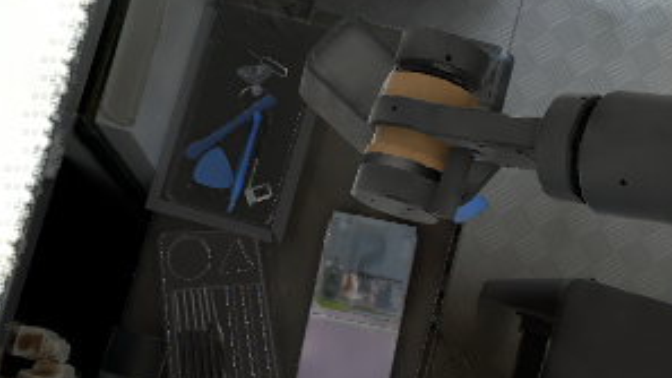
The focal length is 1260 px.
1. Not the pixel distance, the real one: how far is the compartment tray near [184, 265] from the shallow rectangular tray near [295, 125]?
Approx. 147 millimetres.
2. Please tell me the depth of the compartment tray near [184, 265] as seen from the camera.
Approx. 1014 millimetres.
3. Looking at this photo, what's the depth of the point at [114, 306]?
Approx. 1214 millimetres.
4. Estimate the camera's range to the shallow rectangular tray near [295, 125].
Approx. 1040 millimetres.
